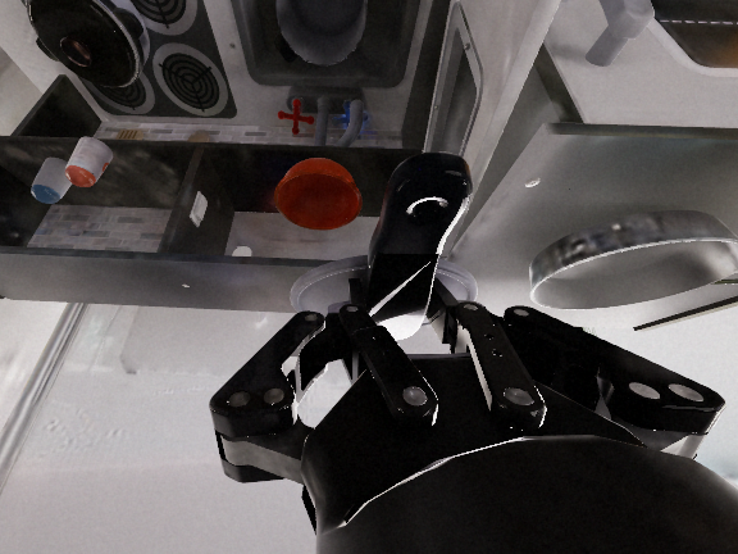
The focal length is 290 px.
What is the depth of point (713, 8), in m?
0.20
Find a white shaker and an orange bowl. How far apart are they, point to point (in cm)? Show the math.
White shaker: pixel (49, 181), depth: about 36.6 cm
Orange bowl: pixel (337, 199), depth: about 39.9 cm
Difference across the image: about 36.9 cm
Depth difference = 39.9 - 36.6 = 3.3 cm
Straight-line distance = sqrt(difference across the image^2 + depth difference^2) = sqrt(36.9^2 + 3.3^2) = 37.0 cm
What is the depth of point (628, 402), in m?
0.08
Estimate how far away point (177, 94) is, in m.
0.51
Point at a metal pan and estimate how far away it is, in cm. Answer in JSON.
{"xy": [698, 257], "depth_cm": 21.1}
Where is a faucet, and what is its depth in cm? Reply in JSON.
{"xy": [358, 104], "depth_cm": 39.7}
